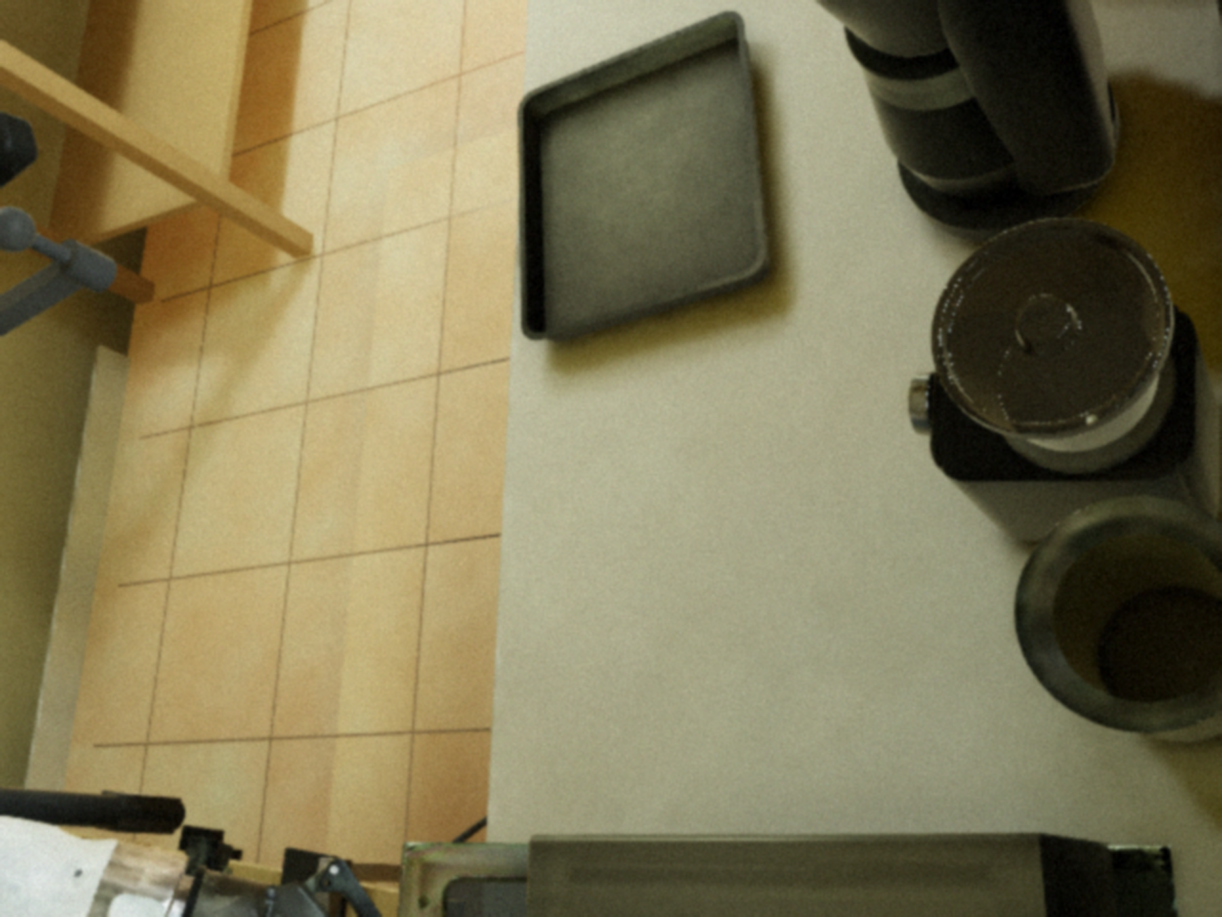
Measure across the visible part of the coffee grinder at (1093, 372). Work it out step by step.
Actual size ≈ 17.0 cm
Edges: (909, 396), (1202, 358)
Size in pixels = sqrt((1202 - 909)^2 + (396 - 358)^2) = 295 px
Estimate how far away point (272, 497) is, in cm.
264.9
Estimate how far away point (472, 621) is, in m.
2.285
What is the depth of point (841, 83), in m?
1.093
